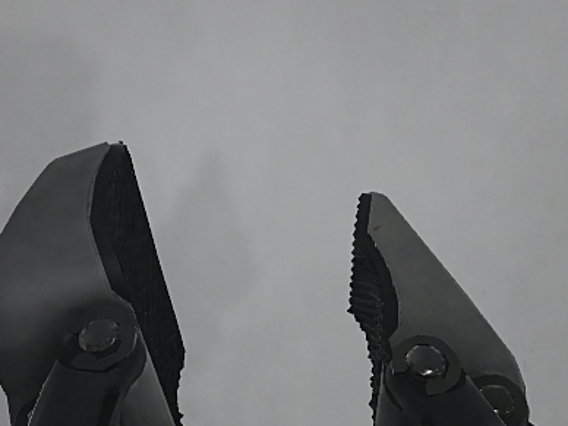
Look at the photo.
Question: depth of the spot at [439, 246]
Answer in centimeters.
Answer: 29.9 centimeters

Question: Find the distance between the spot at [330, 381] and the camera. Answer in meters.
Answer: 0.273 meters

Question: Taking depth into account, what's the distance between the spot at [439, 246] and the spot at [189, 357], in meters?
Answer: 0.134 meters

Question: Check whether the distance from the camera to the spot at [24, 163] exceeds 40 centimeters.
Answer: nope

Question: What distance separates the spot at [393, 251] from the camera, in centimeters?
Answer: 10.6 centimeters

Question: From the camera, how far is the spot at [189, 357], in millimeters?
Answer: 241 millimeters

